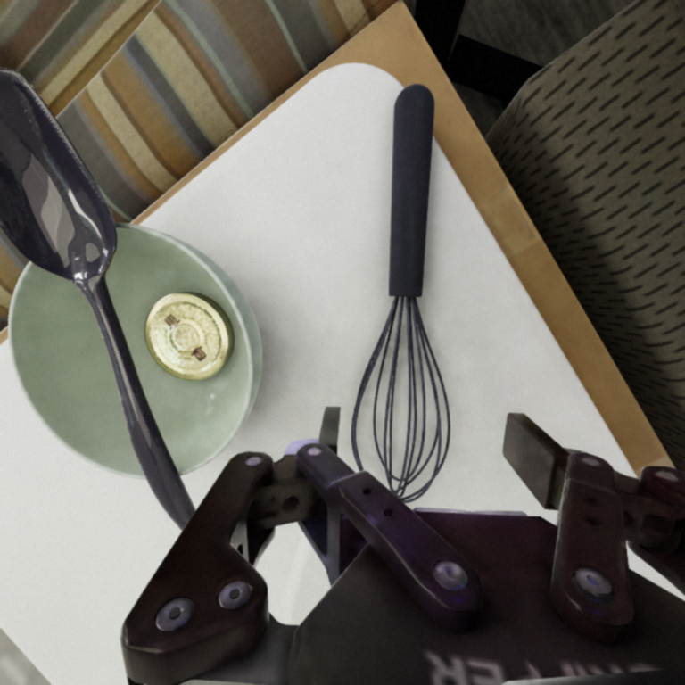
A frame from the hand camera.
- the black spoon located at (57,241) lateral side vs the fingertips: left
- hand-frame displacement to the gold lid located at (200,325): 14.4 cm left, 3.1 cm up, 8.4 cm forward
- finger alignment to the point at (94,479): 26.4 cm left, 11.3 cm down
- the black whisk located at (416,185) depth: 19.8 cm
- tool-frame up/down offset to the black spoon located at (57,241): 8.6 cm up
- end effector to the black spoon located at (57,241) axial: 2.2 cm
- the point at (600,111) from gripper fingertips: 27.2 cm
